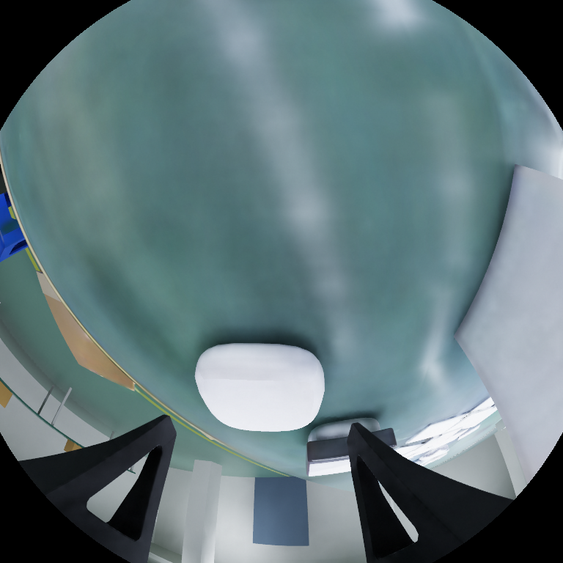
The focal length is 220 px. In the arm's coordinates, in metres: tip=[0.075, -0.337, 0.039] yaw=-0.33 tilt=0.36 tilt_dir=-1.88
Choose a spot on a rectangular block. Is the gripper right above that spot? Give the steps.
Rectangular block: at (343, 466)
Going straight down, the gripper lands at: (259, 403)
Gap right in the image: about 0.064 m
Gap up in the image: about -0.113 m
Image right, in the arm's axes = (cos(yaw), sin(yaw)) = (cos(-0.33), sin(-0.33)) = (0.946, -0.324)
Image up, in the arm's axes = (-sin(yaw), cos(yaw)) = (0.324, 0.946)
Move = gap right * image right + gap up * image up = 0.064 * (0.946, -0.324) + (-0.113) * (0.324, 0.946) = (0.024, -0.128) m
Goal = tip + move = (0.075, -0.337) + (0.024, -0.128) = (0.099, -0.465) m
Length of the move = sqrt(0.024^2 + (-0.128)^2) = 0.130 m
Lined up (within 0.02 m)? 0.130 >= 0.02, so no
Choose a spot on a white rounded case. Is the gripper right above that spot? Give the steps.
White rounded case: at (226, 385)
Going straight down, the gripper lands at: (259, 403)
Gap right in the image: about -0.014 m
Gap up in the image: about 0.013 m
Image right, in the arm's axes = (cos(yaw), sin(yaw)) = (cos(-0.33), sin(-0.33)) = (0.946, -0.324)
Image up, in the arm's axes = (-sin(yaw), cos(yaw)) = (0.324, 0.946)
Move = gap right * image right + gap up * image up = -0.014 * (0.946, -0.324) + 0.013 * (0.324, 0.946) = (-0.009, 0.017) m
Goal = tip + move = (0.075, -0.337) + (-0.009, 0.017) = (0.066, -0.320) m
Length of the move = sqrt((-0.009)^2 + 0.017^2) = 0.019 m
Lined up (within 0.02 m)? 0.019 < 0.02, so yes
